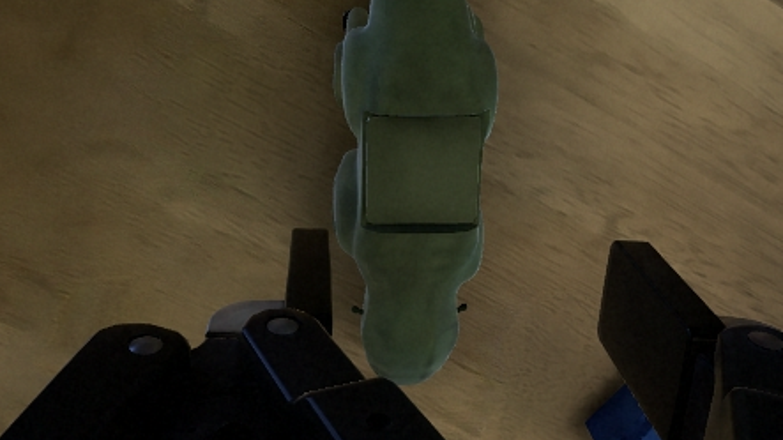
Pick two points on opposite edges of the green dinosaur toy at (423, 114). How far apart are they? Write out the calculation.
True size ≈ 4.0 cm
Edge pixels: (344, 114), (494, 115)
Apparent size = sqrt((494 - 344)^2 + (115 - 114)^2) = 150 px
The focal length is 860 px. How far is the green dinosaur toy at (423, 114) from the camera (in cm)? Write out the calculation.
Depth = focal length * true size / apparent size = 860 * 4.0 / 150 = 22.9 cm
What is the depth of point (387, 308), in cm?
24.5
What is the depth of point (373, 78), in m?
0.22
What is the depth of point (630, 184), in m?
0.29
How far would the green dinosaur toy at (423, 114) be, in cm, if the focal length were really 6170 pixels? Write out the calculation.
Depth = focal length * true size / apparent size = 6170 * 4.0 / 150 = 164.5 cm
